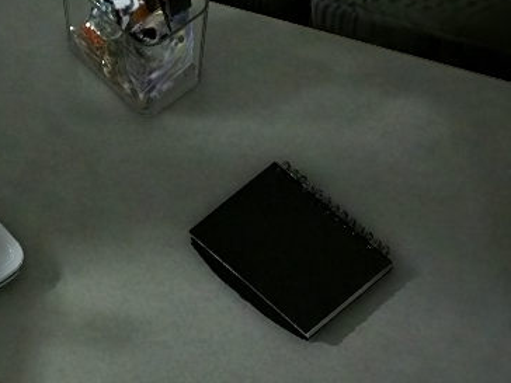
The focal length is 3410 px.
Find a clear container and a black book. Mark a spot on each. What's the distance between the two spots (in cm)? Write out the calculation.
Clear container: at (125, 73), depth ≈ 378.3 cm
Black book: at (247, 240), depth ≈ 371.2 cm
Offset in the image plane ≈ 22.5 cm
Depth offset = 378.3 - 371.2 = 7.1 cm
Straight-line distance = √(offset in the image plane² + depth offset²) = √(22.5² + 7.1²) = 23.6 cm
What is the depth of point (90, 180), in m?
3.786
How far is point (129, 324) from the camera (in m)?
3.682
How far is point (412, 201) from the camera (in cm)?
376.1
